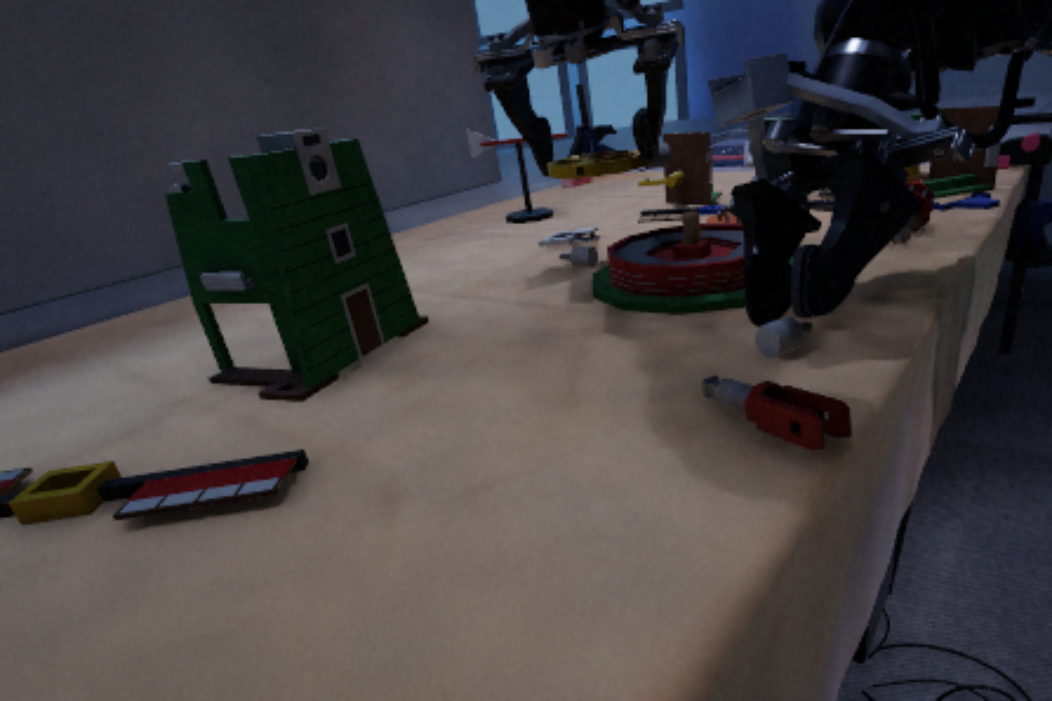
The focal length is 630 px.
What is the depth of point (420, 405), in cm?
36.4
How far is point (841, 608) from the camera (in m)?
0.309
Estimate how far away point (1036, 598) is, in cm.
107.8
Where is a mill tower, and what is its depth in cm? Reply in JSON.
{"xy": [356, 304], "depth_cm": 42.7}
